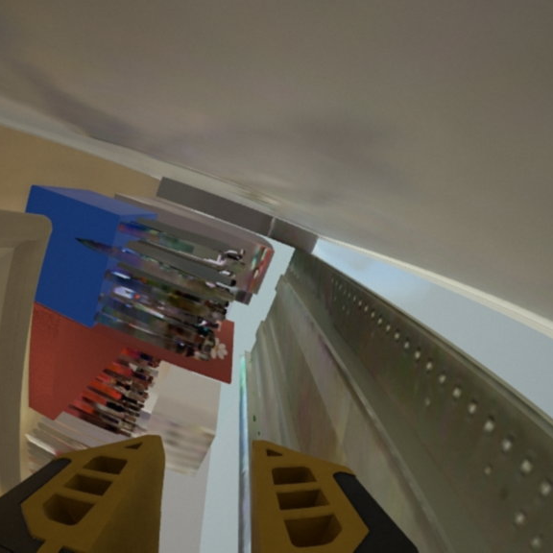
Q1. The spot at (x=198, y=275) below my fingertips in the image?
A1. no

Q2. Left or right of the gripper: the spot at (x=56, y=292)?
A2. left

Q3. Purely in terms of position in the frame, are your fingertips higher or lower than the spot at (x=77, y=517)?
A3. higher

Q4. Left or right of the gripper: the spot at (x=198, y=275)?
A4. left

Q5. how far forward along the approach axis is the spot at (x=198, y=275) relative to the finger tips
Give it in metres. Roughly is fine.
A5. 0.15 m

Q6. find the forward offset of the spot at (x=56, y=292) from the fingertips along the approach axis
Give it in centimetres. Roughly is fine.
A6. 12 cm

